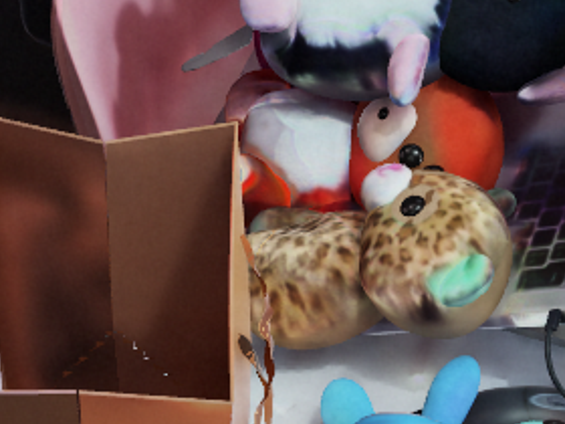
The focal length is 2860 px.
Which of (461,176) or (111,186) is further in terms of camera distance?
(461,176)

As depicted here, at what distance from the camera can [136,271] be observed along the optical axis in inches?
69.98

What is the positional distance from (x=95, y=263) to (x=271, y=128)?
258mm

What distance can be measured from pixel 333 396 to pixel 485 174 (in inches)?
7.60

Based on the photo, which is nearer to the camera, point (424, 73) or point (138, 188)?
point (138, 188)

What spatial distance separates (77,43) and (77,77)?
3.1 cm

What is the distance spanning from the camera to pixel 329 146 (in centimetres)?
197.7

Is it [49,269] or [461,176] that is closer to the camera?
[49,269]

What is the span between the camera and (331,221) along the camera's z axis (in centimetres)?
191.2

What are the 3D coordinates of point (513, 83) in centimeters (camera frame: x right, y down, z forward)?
(15.5, -8.6, 192.2)

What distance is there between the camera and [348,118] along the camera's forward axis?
1.99 m

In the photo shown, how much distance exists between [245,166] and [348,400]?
0.637ft

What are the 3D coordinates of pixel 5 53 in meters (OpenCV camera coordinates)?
(-0.314, -0.179, 3.232)

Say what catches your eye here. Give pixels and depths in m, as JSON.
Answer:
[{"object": "spotted tan plush leopard", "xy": [327, 283], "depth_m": 1.890}]

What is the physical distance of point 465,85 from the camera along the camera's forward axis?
6.440ft

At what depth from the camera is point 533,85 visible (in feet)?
6.29

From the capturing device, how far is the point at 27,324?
1.83 metres

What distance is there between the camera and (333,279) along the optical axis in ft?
6.19
